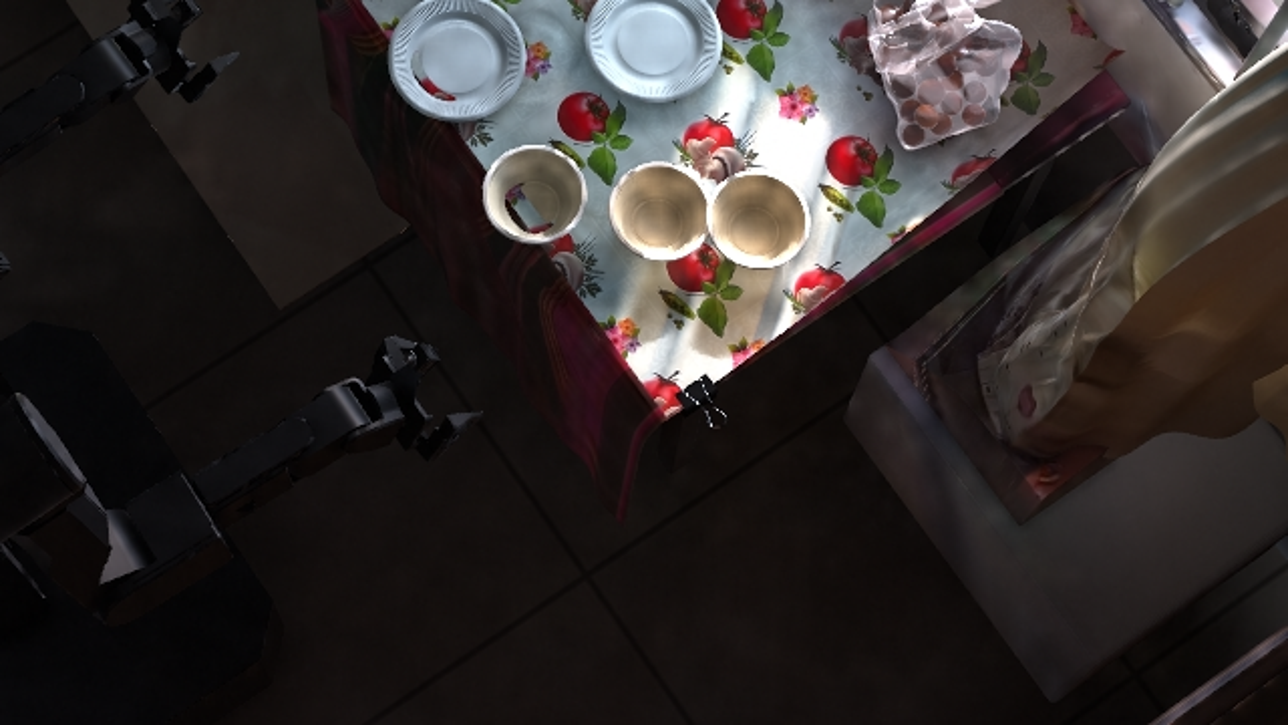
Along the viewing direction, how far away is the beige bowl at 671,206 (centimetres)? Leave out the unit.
373
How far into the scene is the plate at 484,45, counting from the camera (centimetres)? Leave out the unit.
379
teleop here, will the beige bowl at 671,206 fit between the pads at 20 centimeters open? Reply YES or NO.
YES
